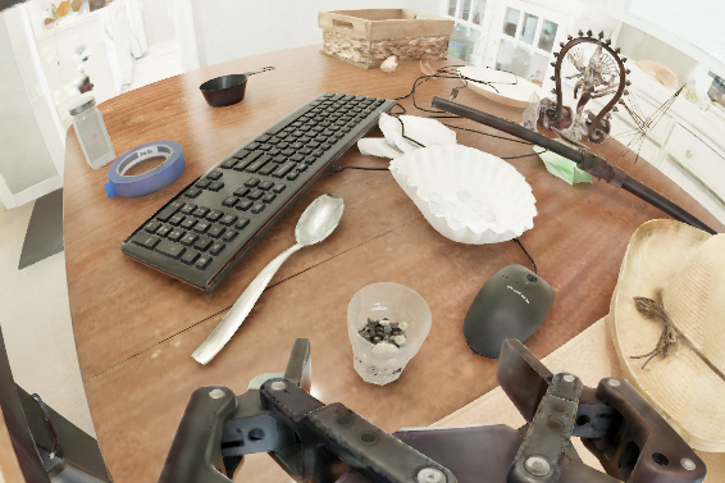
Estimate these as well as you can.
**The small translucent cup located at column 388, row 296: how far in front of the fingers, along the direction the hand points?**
8.3cm.

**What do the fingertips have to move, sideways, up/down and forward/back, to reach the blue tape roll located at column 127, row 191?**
29.3cm left, 7.9cm up, 26.1cm forward.

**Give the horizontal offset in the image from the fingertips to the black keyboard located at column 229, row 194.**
14.8cm left.

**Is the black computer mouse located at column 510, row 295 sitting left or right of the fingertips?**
Right.

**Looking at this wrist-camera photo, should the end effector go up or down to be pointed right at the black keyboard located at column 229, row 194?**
Up.

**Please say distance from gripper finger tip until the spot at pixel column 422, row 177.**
29.1cm.

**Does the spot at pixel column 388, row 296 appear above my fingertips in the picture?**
Yes.

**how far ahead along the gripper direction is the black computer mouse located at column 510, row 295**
10.8cm.

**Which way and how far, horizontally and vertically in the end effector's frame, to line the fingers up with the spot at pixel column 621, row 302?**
25.7cm right, 2.2cm down.

